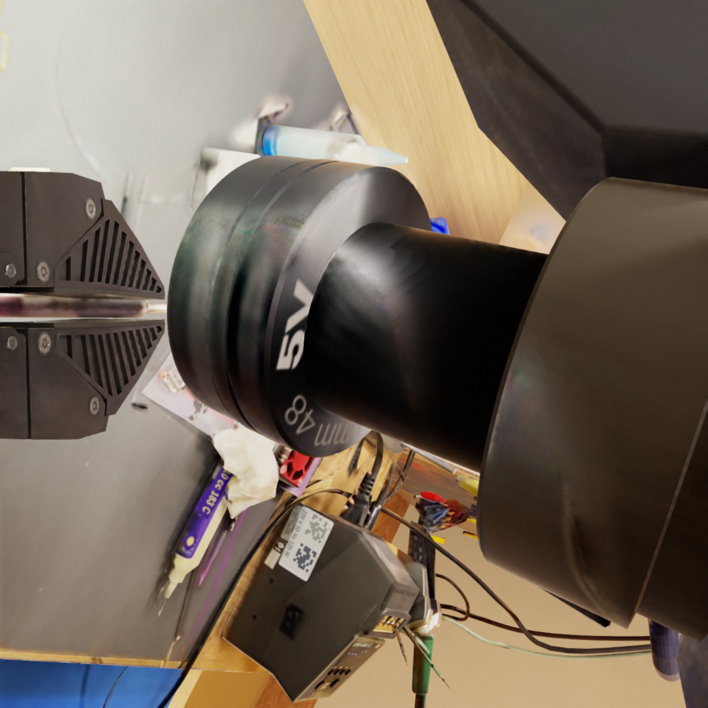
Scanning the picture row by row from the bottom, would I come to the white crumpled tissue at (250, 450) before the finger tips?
yes

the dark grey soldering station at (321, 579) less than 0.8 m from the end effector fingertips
yes

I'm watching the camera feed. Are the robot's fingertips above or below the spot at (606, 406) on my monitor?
above

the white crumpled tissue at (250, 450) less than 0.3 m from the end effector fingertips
yes

